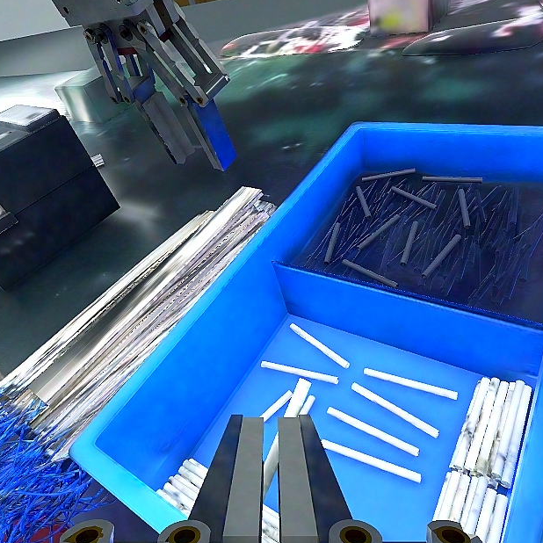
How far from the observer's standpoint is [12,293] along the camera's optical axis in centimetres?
51.1

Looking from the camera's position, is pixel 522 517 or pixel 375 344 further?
pixel 375 344

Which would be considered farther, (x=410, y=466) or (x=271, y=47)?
(x=271, y=47)

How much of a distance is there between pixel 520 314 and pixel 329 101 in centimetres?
54.0

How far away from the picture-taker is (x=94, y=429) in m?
0.221

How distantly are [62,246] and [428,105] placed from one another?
54.8cm

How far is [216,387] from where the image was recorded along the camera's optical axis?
295 millimetres

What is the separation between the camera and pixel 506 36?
2.191ft

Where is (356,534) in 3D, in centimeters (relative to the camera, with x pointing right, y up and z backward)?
(1.6, -5.1, -7.9)

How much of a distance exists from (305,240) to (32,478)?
10.07 inches

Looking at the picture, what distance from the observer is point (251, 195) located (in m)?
0.414

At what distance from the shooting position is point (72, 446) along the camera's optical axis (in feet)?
0.712

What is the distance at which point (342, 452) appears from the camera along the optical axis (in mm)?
259

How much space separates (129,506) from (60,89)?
3.277ft

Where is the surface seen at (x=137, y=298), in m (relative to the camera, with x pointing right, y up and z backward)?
(-0.112, -0.022, -0.342)

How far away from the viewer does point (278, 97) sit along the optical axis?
0.760m

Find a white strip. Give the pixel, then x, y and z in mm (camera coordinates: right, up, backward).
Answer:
(69, 370), at (-149, -73, -302)

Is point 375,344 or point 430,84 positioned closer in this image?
point 375,344

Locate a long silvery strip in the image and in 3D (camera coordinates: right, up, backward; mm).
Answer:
(44, 412), at (-160, -100, -290)
